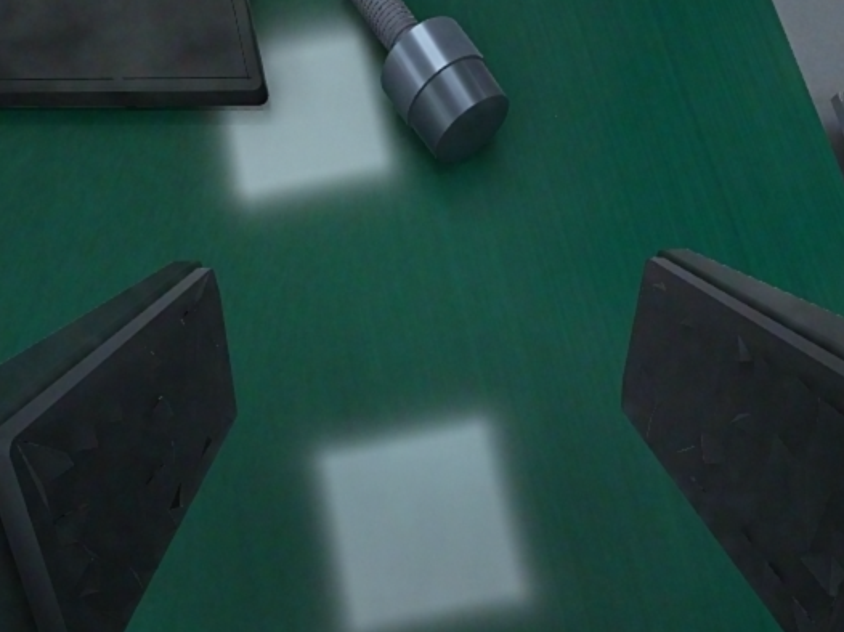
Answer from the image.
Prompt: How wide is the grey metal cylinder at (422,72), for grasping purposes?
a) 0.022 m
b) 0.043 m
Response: b) 0.043 m

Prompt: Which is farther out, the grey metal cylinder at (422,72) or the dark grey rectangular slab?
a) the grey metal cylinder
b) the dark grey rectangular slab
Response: b) the dark grey rectangular slab

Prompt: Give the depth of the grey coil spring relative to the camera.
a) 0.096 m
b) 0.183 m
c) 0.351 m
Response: b) 0.183 m

